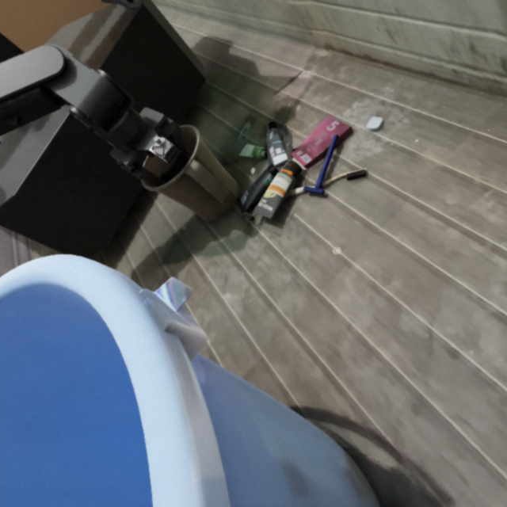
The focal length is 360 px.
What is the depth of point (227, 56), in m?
1.02
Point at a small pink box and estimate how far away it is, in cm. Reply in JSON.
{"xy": [309, 153], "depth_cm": 66.5}
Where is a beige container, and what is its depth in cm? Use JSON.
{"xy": [206, 179], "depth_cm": 62.7}
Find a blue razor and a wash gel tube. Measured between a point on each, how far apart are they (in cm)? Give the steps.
Blue razor: at (336, 137), depth: about 63.1 cm
Wash gel tube: at (276, 195), depth: about 63.0 cm
Difference across the image: about 14.5 cm
Depth difference = 63.1 - 63.0 = 0.1 cm
Distance = sqrt(difference across the image^2 + depth difference^2) = sqrt(14.5^2 + 0.1^2) = 14.5 cm
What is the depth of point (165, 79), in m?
0.85
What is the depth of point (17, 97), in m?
0.49
